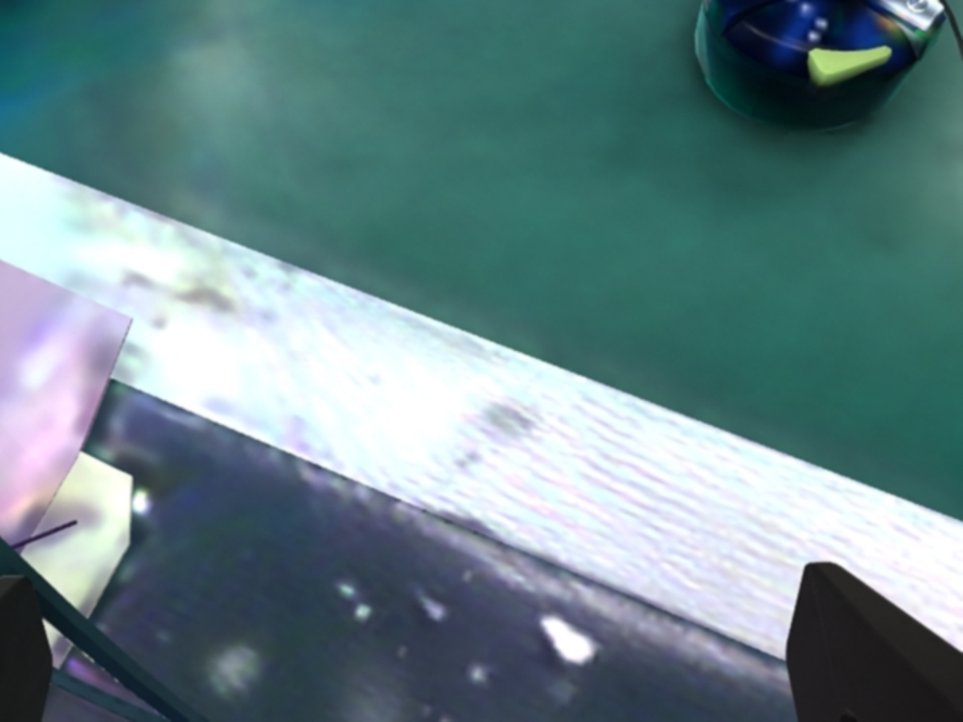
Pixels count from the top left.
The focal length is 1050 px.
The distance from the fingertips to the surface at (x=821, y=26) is 0.225 metres.
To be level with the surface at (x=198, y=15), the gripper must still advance 0.259 metres.
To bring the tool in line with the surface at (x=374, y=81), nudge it left.
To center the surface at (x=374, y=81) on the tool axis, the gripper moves 0.019 metres to the left and 0.015 metres down.
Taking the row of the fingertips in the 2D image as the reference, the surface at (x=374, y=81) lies above it.
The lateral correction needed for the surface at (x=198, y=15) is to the left.
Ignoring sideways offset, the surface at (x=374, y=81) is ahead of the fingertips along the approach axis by 0.237 metres.
